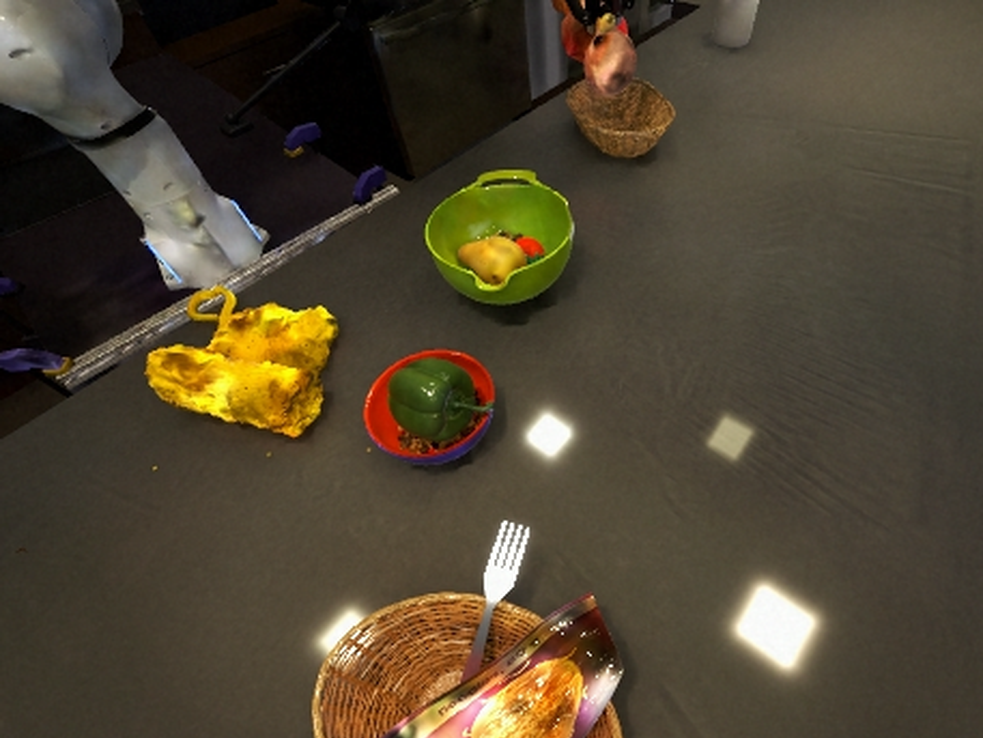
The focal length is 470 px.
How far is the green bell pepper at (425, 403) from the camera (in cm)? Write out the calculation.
True size ≈ 8.6 cm
Edge pixels: (398, 426), (466, 371)
Size in pixels = √((466 − 398)² + (426 − 371)²) = 87 px
Depth = focal length × true size / size in pixels = 470 × 8.6 / 87 = 46.5 cm
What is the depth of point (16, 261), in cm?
87.2
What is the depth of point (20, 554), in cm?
48.0
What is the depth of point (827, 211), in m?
0.708
